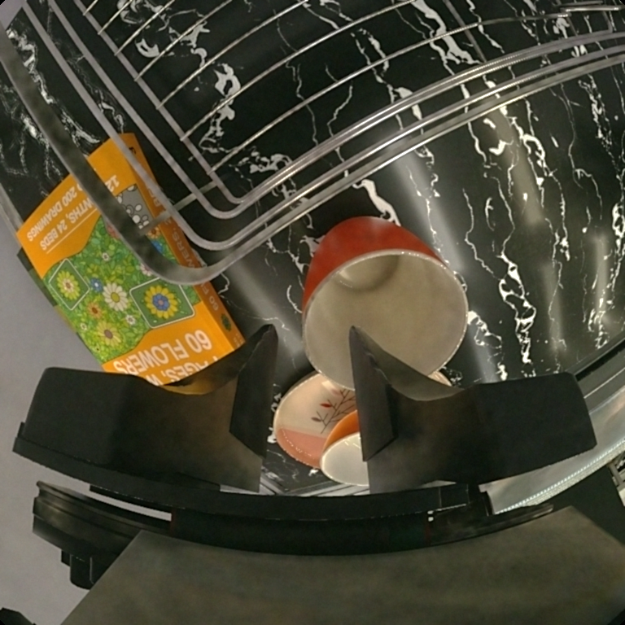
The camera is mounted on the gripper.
What's the camera's distance to the silver wire dish rack seen at 141,251 in centimeters?
The depth is 10.9 cm.

which is deeper the spot at 150,297 or the spot at 267,351
The spot at 150,297 lies farther out.

From the camera's viewpoint, is the spot at 307,294 closer in than the spot at 236,120?
Yes

What's the distance from my viewpoint to the spot at 32,180 in centimeters?
18.0 cm from the camera.

i need the depth for the spot at 92,59
Use centimeters.
Estimated at 10.0 cm.

Quick one: depth of the spot at 619,210 in centimeters?
18.4 cm from the camera.

